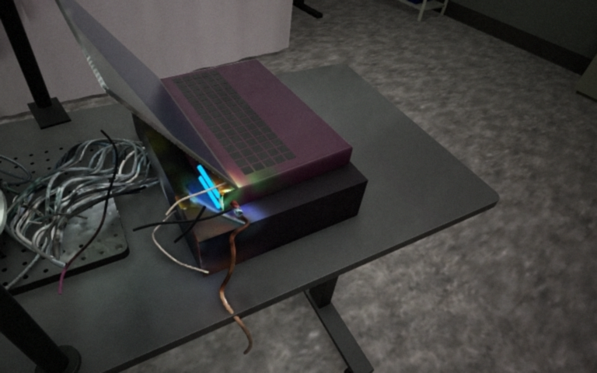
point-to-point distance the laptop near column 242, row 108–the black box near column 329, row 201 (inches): 9.2
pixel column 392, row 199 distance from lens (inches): 30.1
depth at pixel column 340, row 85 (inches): 41.7
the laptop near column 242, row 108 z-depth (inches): 27.6
